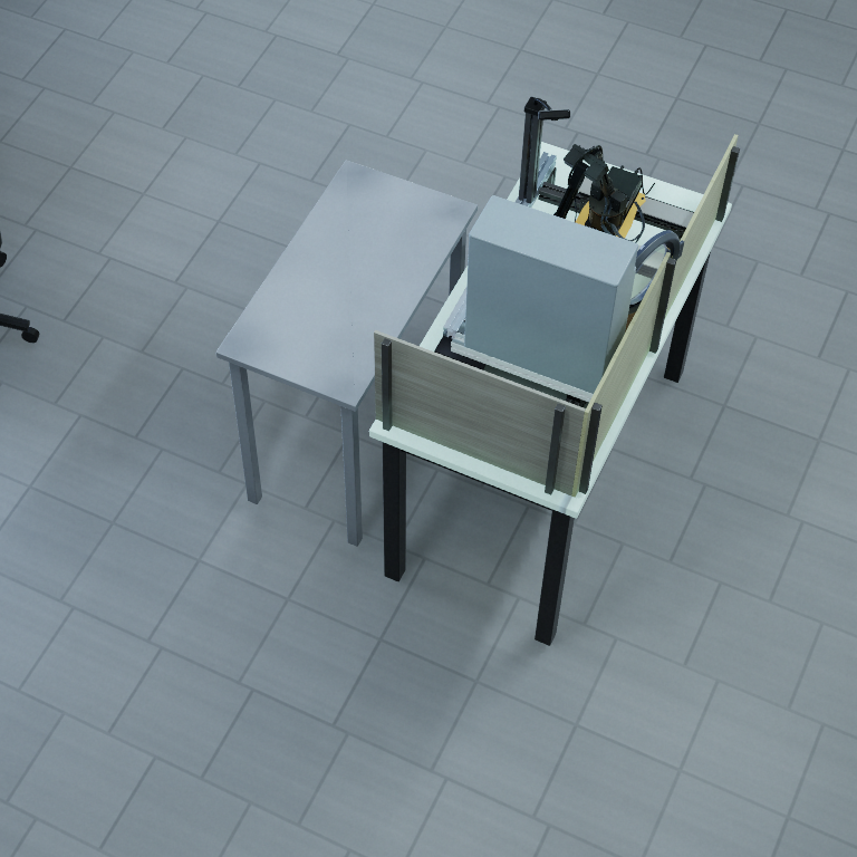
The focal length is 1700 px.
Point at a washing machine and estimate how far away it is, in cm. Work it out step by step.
Location: (519, 270)
Endpoints: (467, 268), (627, 322)
Span in the image = sqrt((627 - 467)^2 + (322 - 268)^2) = 169 px
Physical span ≈ 41.9 cm
Depth = focal length * physical span / span in the image = 1700 * 41.9 / 169 = 421.5 cm
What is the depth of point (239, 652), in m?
4.962
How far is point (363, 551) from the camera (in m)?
5.133
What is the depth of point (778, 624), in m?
4.919
